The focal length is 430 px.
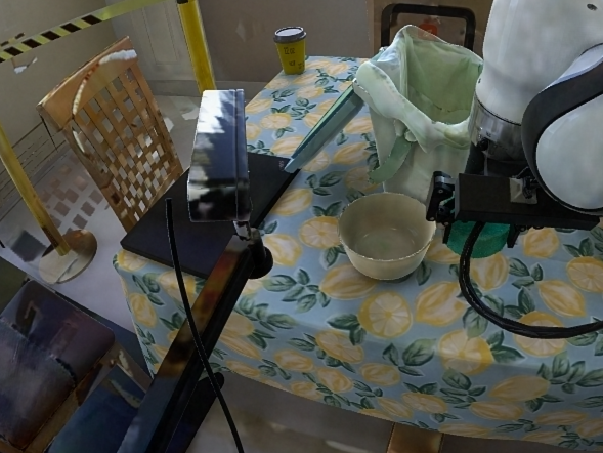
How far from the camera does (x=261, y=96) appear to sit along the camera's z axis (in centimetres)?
112.4

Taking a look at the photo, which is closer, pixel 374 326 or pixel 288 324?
pixel 374 326

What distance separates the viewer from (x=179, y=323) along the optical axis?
30.21 inches

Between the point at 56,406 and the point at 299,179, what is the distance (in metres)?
0.806

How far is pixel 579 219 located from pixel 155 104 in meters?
1.233

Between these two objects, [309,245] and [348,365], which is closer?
[348,365]

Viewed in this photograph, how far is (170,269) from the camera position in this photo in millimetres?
716

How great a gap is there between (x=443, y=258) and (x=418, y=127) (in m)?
0.226

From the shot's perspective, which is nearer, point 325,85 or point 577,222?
point 577,222

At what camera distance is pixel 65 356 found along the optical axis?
951 millimetres

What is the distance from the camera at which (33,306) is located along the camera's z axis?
1073 mm

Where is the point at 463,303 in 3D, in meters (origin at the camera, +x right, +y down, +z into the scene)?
(0.226, 0.112, 0.576)

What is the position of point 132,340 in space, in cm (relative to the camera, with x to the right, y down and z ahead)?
(-64.3, 42.7, 151.9)

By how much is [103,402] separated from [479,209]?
4.788 feet

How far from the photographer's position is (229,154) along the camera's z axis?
0.908 feet

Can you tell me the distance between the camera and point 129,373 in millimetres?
1099

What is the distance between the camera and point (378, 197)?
67.6 cm
